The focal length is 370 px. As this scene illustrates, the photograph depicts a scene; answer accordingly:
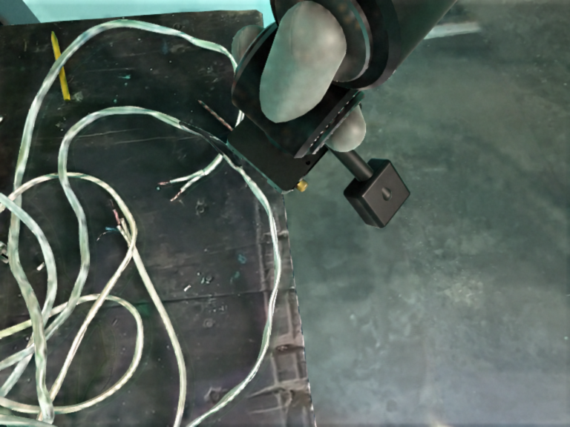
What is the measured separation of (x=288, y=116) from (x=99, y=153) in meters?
0.330

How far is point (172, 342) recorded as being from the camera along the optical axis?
1.234ft

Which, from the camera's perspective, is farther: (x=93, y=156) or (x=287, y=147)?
(x=93, y=156)

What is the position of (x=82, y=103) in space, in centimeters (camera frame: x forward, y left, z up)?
(43.9, 23.7, 12.9)

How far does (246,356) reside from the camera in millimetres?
386

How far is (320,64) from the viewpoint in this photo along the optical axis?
0.139 m

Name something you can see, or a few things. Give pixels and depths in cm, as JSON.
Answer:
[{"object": "long white cable", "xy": [71, 199], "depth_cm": 40.3}]

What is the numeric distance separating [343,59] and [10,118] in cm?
44.3

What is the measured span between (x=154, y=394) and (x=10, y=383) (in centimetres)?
13.4

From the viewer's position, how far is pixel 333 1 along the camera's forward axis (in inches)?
5.07

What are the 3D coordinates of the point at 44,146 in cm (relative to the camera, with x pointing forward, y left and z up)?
(42.5, 27.3, 7.6)

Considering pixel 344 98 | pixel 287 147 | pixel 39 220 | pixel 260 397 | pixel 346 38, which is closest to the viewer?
pixel 346 38

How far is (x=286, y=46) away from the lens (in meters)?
0.138

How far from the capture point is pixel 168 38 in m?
0.464

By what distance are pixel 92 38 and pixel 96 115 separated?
0.108 meters

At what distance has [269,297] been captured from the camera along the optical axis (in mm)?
401

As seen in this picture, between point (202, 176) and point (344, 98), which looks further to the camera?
point (202, 176)

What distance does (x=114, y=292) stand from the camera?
39.3 centimetres
